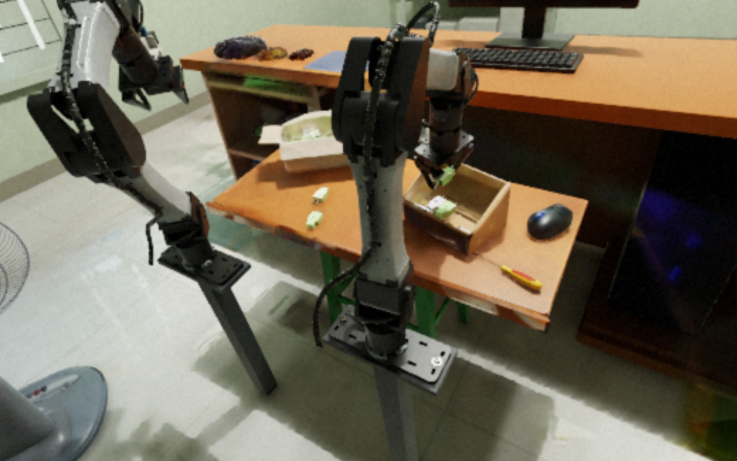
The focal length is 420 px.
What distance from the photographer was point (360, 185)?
1.731 feet

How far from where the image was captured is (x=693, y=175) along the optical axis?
106.0 centimetres

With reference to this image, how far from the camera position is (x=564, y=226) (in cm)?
86.6

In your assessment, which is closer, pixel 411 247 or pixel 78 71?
pixel 78 71

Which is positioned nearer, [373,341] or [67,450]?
[373,341]

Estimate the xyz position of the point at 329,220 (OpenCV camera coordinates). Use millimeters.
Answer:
(-93, -23, 998)

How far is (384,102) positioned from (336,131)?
0.067 meters

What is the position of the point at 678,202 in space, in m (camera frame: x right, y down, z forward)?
(0.744, -0.068, 1.037)

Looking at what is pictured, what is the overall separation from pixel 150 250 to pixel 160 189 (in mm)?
238

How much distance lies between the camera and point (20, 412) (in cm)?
105.0

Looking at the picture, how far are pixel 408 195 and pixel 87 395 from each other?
112.7 cm

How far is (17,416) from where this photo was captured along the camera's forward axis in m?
1.047

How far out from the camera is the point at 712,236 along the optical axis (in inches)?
40.85

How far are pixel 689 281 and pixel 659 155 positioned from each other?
0.340 meters

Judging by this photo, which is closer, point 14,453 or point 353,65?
point 353,65

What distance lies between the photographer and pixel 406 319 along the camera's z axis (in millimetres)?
626

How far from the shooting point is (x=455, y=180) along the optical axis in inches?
37.20
